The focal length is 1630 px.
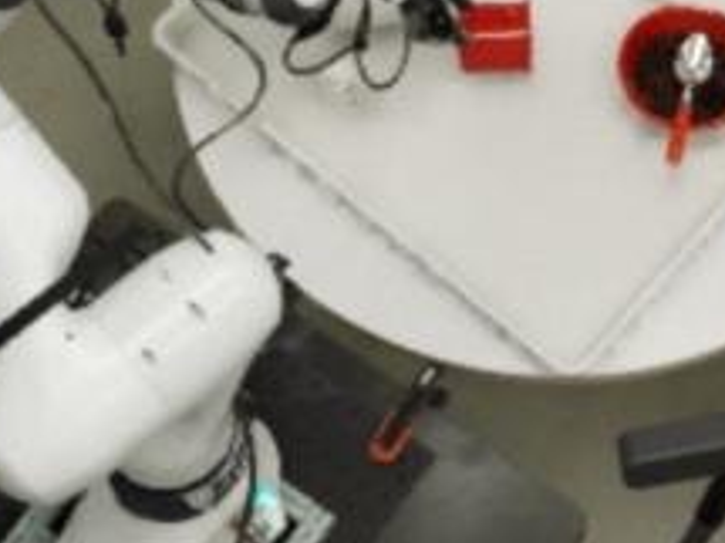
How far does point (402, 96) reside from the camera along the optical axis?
6.160ft

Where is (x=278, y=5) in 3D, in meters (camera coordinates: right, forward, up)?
(-0.079, 1.558, 0.253)

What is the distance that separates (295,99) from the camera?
1.89 m

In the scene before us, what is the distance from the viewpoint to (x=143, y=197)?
2676mm

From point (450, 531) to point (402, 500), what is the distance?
54 millimetres

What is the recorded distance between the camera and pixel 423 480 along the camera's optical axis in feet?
5.27

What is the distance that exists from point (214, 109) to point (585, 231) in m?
0.45

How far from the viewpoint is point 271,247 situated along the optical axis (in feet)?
5.99

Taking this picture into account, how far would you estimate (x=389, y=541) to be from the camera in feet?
5.21

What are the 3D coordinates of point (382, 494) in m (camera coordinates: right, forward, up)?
(0.021, 1.591, -0.214)

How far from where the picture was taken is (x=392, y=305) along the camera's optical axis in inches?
70.50

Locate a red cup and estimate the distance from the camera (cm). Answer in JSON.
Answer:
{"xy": [504, 55], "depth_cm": 181.5}

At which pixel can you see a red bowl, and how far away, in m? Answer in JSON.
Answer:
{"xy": [709, 18], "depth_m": 1.832}

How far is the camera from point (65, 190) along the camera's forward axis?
4.040ft
